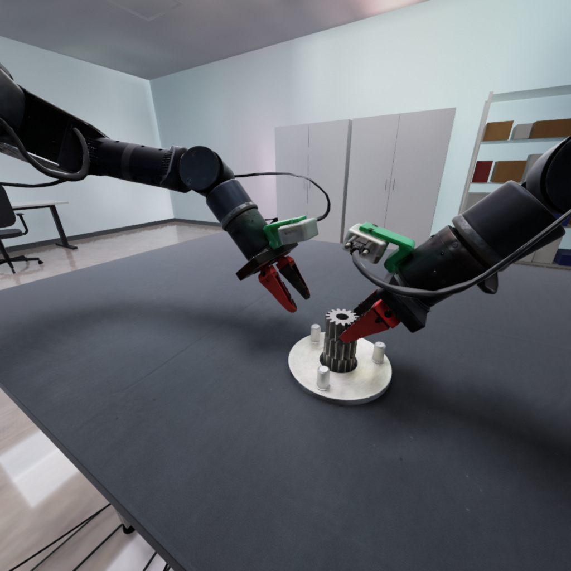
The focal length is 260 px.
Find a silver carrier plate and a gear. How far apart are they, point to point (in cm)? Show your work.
Silver carrier plate: at (334, 390), depth ≈ 30.7 cm
Gear: at (337, 348), depth ≈ 32.5 cm
Offset in the image plane ≈ 4.5 cm
Depth offset = 32.5 - 30.7 = 1.8 cm
Distance = sqrt(offset in the image plane^2 + depth offset^2) = sqrt(4.5^2 + 1.8^2) = 4.8 cm
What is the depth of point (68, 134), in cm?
38.5
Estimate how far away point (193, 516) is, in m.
0.203
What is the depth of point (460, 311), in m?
0.491
